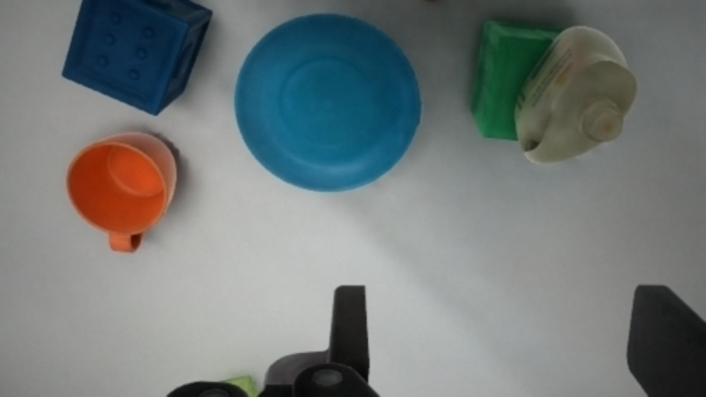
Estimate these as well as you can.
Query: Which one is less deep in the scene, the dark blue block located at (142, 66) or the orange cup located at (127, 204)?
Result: dark blue block
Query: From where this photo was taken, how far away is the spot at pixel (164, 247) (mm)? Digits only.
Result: 467
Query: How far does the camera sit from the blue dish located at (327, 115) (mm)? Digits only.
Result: 380
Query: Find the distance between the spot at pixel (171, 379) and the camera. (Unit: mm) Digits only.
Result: 507
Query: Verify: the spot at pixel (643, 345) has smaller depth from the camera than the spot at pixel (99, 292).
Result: yes
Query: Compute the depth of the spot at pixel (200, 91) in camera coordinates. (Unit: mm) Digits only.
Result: 425
